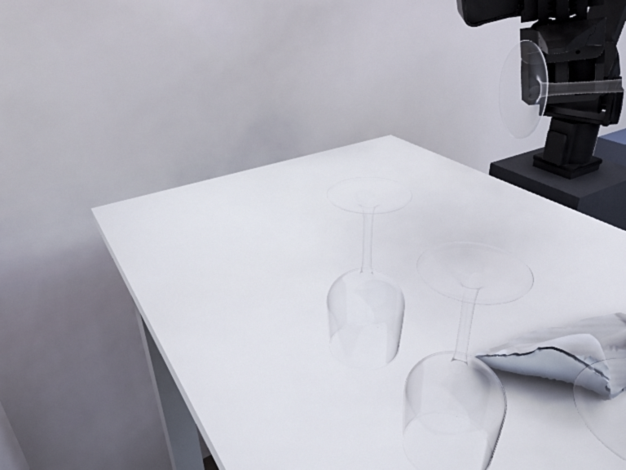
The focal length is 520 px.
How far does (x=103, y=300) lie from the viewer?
2.877ft

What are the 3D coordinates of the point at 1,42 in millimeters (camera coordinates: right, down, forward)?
(-397, -245, 660)

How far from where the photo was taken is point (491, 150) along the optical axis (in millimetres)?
1249

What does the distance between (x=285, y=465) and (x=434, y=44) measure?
91.7 centimetres

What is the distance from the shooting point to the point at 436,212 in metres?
0.60

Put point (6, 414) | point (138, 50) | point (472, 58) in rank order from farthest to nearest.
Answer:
point (472, 58) → point (6, 414) → point (138, 50)

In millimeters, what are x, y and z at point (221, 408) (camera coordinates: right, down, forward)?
(-62, 118, 353)

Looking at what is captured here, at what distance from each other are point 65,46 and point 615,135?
1.42 metres

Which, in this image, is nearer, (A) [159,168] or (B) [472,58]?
(A) [159,168]

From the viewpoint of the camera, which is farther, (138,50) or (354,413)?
(138,50)

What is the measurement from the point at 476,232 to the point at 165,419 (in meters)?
0.48

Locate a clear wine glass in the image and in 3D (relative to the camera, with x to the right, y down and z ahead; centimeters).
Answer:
[522, 114], at (12.2, -7.0, 30.1)

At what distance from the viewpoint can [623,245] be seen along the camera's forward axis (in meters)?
0.53

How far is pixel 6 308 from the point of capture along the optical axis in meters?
0.80

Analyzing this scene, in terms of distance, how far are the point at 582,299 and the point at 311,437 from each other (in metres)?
0.27

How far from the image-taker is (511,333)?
413 mm

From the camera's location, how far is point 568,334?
405 millimetres

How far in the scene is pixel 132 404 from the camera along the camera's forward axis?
3.263ft
